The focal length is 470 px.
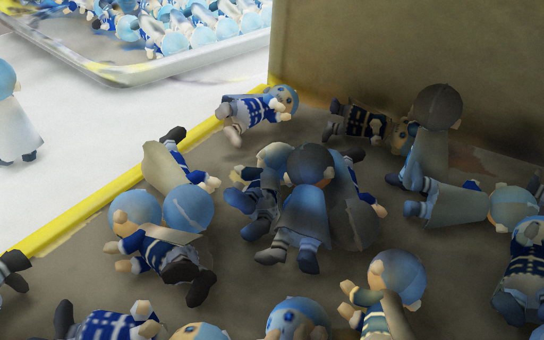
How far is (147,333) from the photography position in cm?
14.3

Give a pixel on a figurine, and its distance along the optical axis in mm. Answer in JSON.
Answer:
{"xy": [174, 181], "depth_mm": 230}

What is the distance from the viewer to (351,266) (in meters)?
0.216

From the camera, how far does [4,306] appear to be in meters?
0.185

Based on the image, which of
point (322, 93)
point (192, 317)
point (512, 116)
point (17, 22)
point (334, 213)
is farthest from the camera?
point (17, 22)

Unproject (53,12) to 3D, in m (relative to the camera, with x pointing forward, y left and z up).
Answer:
(0.503, 0.236, 0.170)

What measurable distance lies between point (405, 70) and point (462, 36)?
42mm

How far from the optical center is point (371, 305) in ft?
0.579

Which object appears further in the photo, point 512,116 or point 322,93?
point 322,93

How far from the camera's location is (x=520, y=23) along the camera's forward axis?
26.8cm

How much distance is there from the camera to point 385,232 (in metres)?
0.236

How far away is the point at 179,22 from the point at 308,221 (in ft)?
0.940

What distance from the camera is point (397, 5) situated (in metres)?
0.297

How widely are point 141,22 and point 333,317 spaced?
316 mm

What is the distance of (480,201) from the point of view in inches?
9.21

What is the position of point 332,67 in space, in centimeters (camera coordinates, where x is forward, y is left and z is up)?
(34.0, -4.4, 7.5)

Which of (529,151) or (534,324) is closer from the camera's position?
(534,324)

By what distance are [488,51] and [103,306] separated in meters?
0.255
